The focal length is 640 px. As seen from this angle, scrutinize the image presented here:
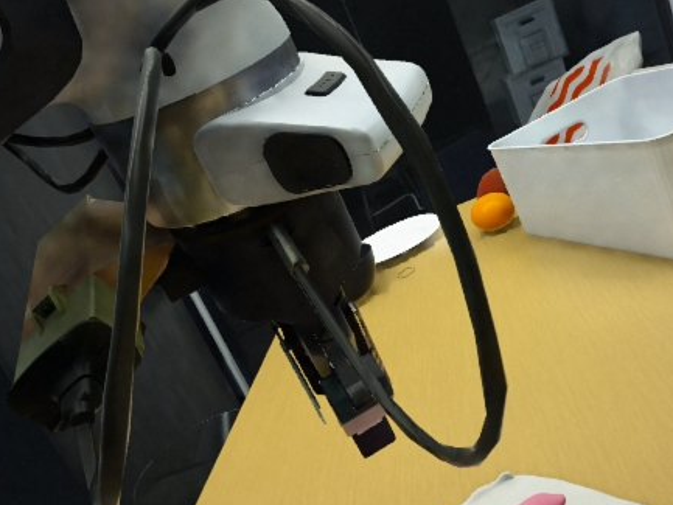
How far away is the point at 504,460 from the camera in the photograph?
21.66 inches

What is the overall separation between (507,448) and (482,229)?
597 millimetres

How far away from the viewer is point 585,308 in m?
0.726

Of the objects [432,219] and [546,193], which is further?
[432,219]

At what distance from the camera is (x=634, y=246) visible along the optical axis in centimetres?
78.3

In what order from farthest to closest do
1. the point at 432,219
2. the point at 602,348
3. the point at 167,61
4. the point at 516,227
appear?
the point at 432,219 > the point at 516,227 > the point at 602,348 > the point at 167,61

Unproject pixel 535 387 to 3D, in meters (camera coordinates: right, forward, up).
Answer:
(0.200, 0.628, -0.136)

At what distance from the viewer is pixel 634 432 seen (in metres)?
0.507

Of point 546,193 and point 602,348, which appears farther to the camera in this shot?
point 546,193

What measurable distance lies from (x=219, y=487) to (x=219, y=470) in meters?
0.038

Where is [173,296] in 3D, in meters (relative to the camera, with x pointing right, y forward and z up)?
(-0.071, 0.285, -0.019)

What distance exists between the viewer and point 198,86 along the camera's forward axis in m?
0.224

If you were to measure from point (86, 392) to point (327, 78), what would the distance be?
0.447 ft

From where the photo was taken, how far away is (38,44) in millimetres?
201

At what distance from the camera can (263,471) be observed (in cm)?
72.2

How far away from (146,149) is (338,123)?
90 millimetres

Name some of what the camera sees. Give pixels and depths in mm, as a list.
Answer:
- white plate [400,235]: 1354 mm
- orange fruit [501,208]: 1079 mm

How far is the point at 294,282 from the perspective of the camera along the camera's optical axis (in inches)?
10.70
